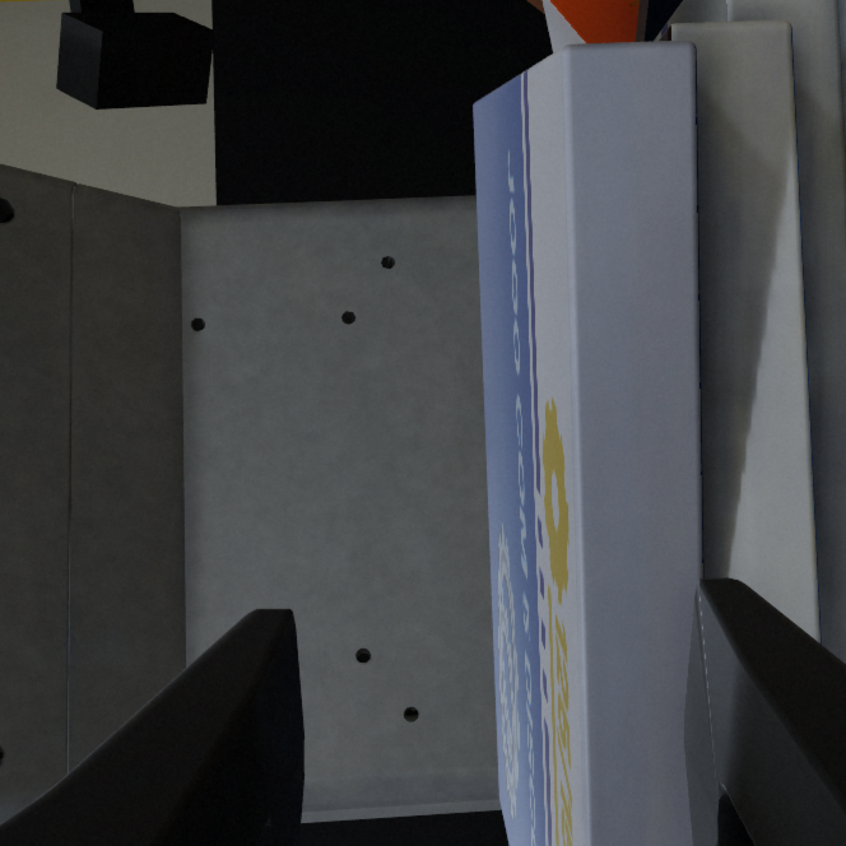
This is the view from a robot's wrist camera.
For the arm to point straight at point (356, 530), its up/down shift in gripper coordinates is 7 inches down.
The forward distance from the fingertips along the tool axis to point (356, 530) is 11 inches.
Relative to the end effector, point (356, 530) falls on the left.
